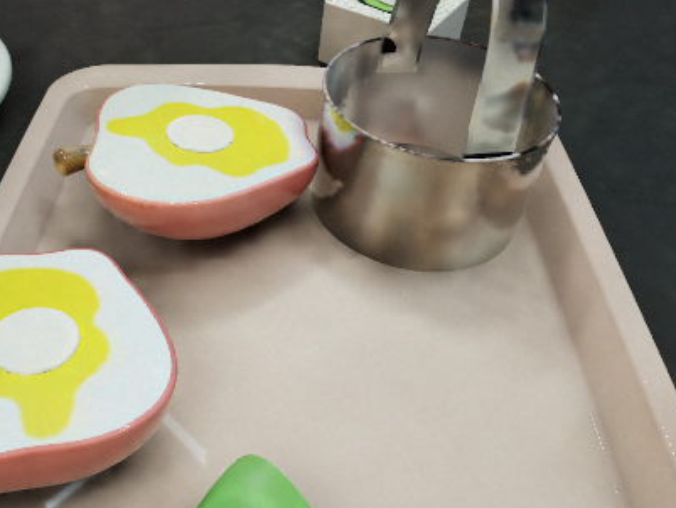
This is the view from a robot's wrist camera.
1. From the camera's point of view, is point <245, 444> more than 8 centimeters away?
yes
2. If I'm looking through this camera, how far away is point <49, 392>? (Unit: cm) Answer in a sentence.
The distance between the lens and point <49, 392> is 11 centimeters.
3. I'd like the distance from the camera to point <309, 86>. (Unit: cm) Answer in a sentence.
From the lens, point <309, 86> is about 22 centimeters away.
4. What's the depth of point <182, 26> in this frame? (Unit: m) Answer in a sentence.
Seen from the camera, point <182, 26> lies at a depth of 0.27 meters.
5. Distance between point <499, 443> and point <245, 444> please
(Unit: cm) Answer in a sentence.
As the crow flies, point <499, 443> to point <245, 444> is 5 centimeters.
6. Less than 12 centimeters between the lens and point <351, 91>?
no
